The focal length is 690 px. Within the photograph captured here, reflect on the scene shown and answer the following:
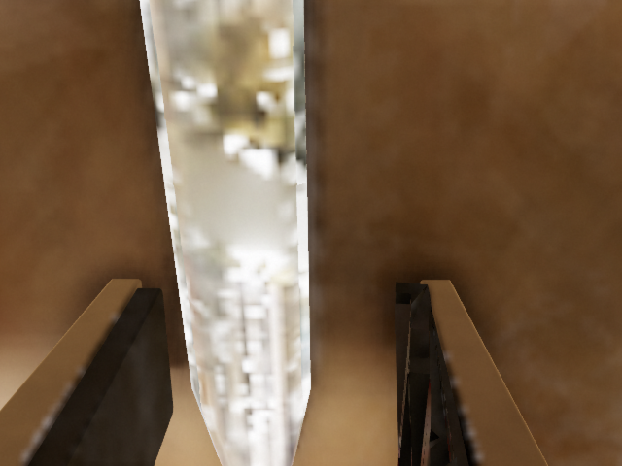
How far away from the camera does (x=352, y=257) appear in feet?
0.308

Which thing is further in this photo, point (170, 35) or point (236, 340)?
point (236, 340)

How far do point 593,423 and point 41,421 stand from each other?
0.278 ft

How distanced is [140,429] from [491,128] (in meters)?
0.054

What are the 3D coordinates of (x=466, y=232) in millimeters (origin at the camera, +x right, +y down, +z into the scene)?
(21, 0, 92)

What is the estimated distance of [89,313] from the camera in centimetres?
8.1

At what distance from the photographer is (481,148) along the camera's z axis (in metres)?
0.085

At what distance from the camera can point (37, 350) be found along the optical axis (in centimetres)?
10.4

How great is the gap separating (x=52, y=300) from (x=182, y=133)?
0.115ft

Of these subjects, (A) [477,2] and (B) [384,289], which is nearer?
(A) [477,2]

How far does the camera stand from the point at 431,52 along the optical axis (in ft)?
0.261

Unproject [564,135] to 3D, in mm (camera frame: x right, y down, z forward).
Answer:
(31, -12, 84)

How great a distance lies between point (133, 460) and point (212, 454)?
4.0cm

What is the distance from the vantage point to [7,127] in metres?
0.086

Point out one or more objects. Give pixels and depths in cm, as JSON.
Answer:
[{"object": "silver metal strip", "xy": [257, 184], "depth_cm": 8.4}]

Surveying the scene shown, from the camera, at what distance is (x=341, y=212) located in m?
0.090

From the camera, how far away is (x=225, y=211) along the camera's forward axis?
86 millimetres
